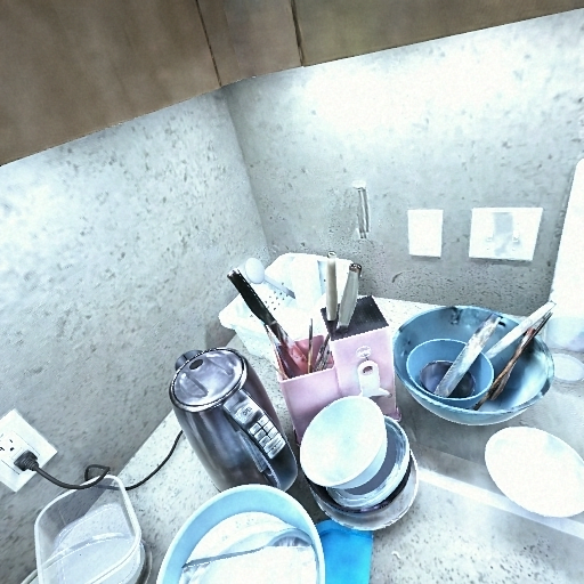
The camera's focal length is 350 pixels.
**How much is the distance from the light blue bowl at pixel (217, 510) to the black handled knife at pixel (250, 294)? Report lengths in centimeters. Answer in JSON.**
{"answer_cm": 33.5}

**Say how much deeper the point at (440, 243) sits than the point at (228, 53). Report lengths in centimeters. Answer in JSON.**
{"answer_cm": 36.5}

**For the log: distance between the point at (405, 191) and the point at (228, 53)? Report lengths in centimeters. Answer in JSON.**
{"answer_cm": 46.9}

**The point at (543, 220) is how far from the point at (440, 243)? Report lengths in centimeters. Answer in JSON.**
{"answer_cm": 19.1}

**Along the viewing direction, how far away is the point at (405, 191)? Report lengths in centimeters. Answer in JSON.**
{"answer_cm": 76.3}

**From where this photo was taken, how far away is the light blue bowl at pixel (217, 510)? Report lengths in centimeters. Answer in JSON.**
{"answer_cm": 52.8}

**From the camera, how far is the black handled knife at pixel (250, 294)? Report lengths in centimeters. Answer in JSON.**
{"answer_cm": 61.0}

